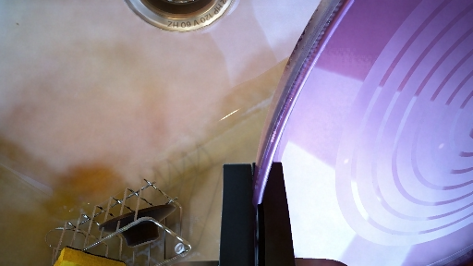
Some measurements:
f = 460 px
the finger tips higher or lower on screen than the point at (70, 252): higher
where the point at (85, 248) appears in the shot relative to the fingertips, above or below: below
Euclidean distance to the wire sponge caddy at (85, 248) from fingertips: 38.7 cm
